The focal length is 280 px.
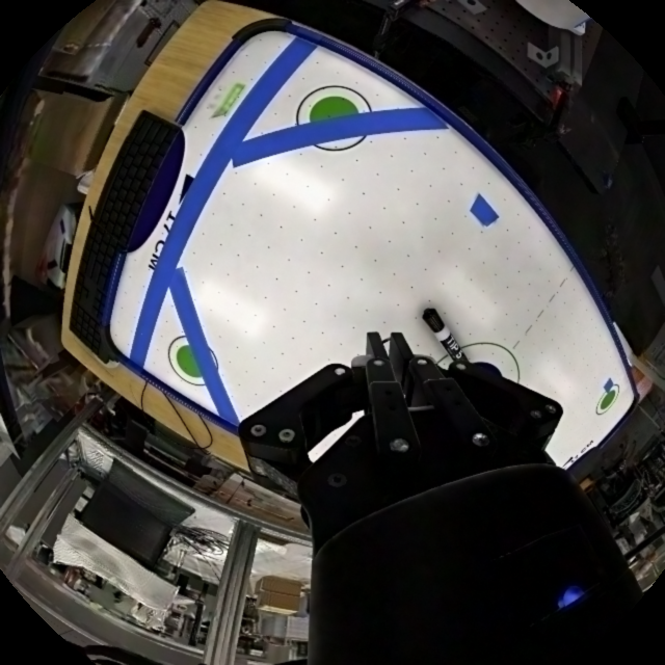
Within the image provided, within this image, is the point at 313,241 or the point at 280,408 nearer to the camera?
the point at 280,408

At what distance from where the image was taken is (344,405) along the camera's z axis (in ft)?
0.42

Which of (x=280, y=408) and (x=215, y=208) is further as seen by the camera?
(x=215, y=208)

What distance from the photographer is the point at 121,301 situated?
0.31 metres

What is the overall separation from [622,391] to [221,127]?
2.776 ft

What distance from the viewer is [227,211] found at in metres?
0.27

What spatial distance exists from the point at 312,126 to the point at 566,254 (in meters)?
0.35

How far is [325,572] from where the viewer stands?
0.134 feet

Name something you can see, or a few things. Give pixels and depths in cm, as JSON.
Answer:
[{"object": "carton", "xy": [292, 591], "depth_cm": 93.5}, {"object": "laptop", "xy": [103, 519], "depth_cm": 58.1}]

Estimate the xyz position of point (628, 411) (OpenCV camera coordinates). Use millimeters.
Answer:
(729, 196, 395)

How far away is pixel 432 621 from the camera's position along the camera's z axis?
0.069ft

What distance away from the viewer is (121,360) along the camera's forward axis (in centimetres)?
33.5

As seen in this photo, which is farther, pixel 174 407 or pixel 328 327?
pixel 174 407

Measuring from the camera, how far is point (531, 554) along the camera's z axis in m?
0.02

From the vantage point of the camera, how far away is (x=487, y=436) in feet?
0.24

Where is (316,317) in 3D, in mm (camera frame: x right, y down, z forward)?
(-18, -17, 316)

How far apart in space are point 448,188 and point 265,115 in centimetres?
20.7

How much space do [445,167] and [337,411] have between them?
267mm
